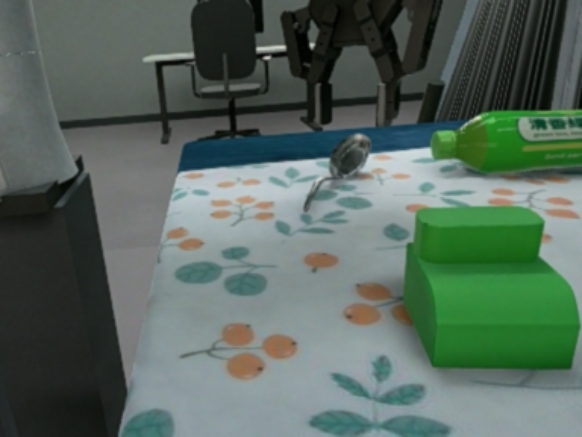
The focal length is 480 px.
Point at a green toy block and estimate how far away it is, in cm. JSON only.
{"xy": [463, 319], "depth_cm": 22.2}
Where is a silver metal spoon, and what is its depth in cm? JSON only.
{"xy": [361, 144], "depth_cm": 54.4}
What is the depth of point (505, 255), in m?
0.24
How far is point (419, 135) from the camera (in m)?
0.70
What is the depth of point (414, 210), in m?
0.42
